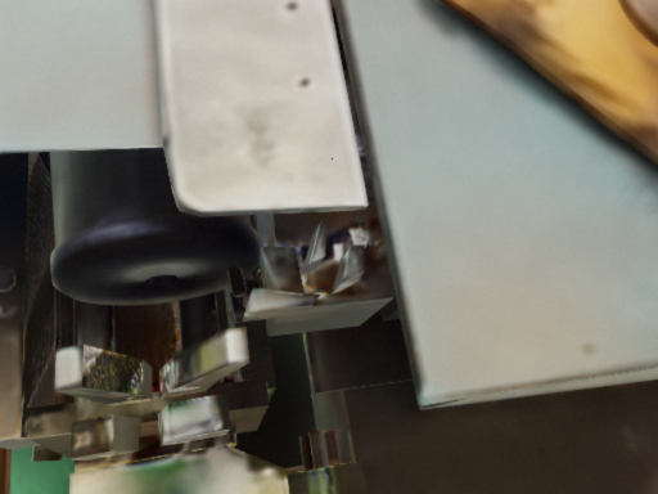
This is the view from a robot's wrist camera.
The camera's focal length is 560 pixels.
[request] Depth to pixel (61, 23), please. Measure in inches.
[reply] Estimated at 7.7 in.
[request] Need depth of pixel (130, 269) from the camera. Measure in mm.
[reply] The depth is 202 mm.
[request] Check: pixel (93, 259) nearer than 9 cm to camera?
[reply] no
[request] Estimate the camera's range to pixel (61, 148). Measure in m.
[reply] The camera is 0.180 m from pixel (61, 148).
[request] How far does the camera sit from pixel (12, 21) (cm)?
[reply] The depth is 19.3 cm.
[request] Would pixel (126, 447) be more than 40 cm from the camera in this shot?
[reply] no
